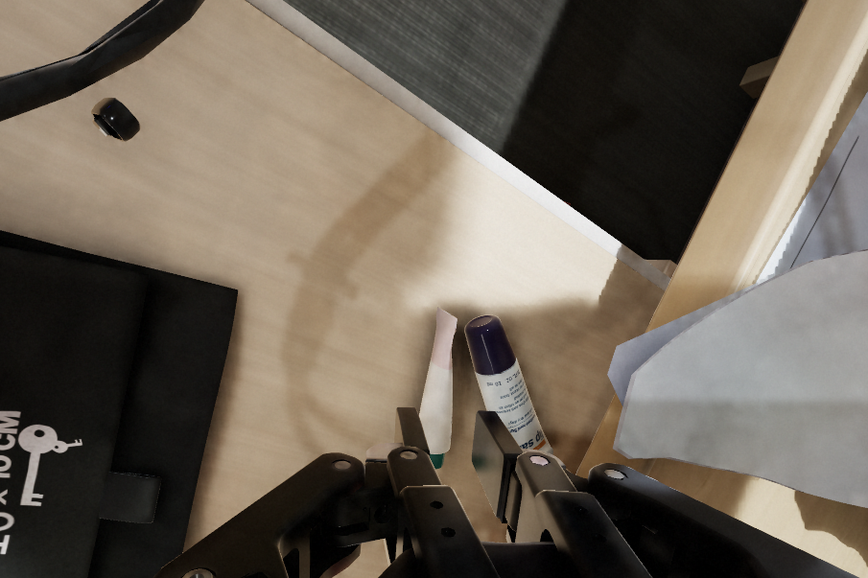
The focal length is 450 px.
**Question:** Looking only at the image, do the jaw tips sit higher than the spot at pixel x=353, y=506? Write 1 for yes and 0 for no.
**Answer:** 1.

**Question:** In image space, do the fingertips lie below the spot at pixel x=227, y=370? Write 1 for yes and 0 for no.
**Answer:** 1.

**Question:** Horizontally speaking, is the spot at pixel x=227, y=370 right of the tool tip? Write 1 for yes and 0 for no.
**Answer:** 0

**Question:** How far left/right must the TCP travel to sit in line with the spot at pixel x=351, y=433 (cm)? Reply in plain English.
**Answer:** Relative to the jaws, the side-to-side position of the spot at pixel x=351, y=433 is 3.6 centimeters left.

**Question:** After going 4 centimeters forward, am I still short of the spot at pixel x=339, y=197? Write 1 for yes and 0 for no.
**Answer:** 0

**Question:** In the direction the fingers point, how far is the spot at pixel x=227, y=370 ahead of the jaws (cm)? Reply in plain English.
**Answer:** To be level with the spot at pixel x=227, y=370, the gripper must still advance 1.1 centimeters.

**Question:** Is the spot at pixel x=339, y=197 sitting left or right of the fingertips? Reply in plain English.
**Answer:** Measured against the claw, the spot at pixel x=339, y=197 lies left.

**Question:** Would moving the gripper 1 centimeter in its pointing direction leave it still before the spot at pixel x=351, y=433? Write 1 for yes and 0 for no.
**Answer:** 1

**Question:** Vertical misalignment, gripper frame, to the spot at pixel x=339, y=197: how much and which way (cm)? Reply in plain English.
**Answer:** The TCP, moving up or down in the tool frame to center on the spot at pixel x=339, y=197, needs to go 8.7 centimeters up.

